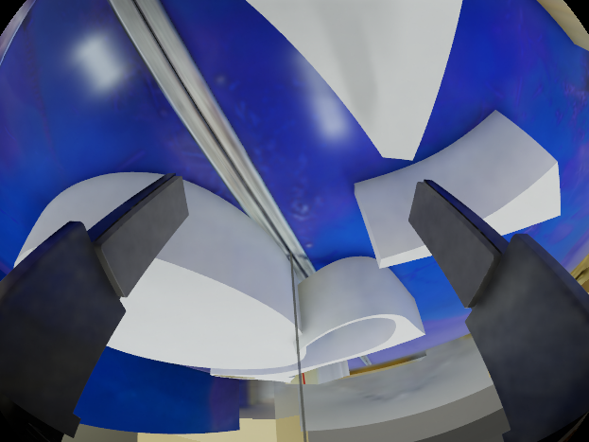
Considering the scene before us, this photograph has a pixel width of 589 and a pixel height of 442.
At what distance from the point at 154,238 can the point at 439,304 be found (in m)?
0.849

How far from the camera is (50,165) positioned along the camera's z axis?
0.683 ft

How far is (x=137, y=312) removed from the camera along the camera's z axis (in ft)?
0.941

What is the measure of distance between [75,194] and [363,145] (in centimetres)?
36.2

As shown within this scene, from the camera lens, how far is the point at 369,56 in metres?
0.088

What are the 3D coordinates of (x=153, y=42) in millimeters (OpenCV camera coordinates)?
(-124, -158, 145)

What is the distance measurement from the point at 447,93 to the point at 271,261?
0.301 meters

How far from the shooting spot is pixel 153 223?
6.6 cm

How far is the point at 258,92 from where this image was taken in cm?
19.7

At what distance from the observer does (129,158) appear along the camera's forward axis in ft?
0.754

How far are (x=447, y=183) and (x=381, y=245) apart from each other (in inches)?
4.20

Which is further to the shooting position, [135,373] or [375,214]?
[135,373]

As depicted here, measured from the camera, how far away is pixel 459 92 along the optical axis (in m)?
0.193

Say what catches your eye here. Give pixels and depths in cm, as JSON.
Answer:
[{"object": "curved white strip", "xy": [384, 316], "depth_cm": 32.9}]

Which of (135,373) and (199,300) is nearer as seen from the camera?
(199,300)

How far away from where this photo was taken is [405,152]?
129 millimetres

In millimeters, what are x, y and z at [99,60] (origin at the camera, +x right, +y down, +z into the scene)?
(-189, -156, 141)

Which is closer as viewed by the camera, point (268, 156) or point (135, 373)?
point (268, 156)
